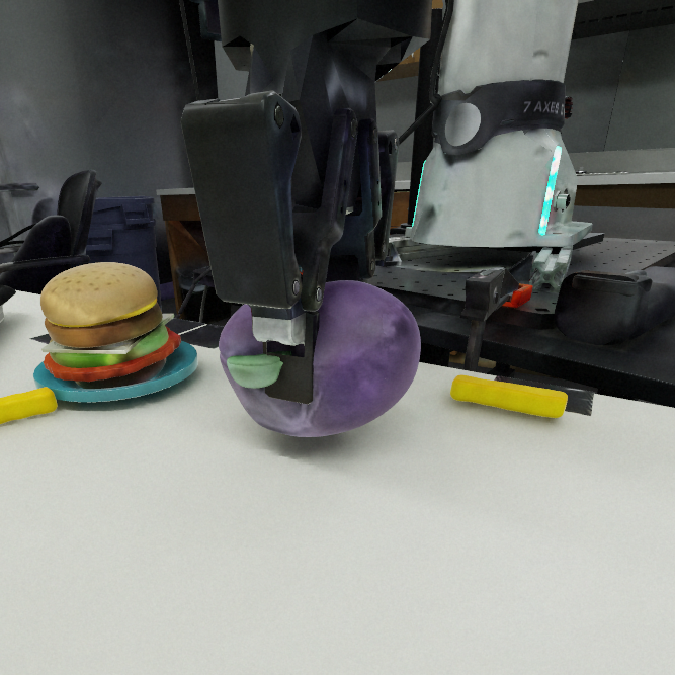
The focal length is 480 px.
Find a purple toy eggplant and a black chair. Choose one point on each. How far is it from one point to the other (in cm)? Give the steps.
Purple toy eggplant: pixel (372, 347), depth ~ 17.7 cm
Black chair: pixel (78, 206), depth ~ 183.2 cm
Gap across the image ~ 103.6 cm
Depth gap = 183.2 - 17.7 = 165.5 cm
Distance = sqrt(gap across the image**2 + depth gap**2) = sqrt(103.6**2 + 165.5**2) = 195.3 cm
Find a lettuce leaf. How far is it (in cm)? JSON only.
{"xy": [92, 361], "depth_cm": 26.4}
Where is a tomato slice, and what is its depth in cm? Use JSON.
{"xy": [123, 366], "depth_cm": 26.4}
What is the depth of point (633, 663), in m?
0.118
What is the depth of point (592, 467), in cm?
19.7
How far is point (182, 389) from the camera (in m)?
0.288
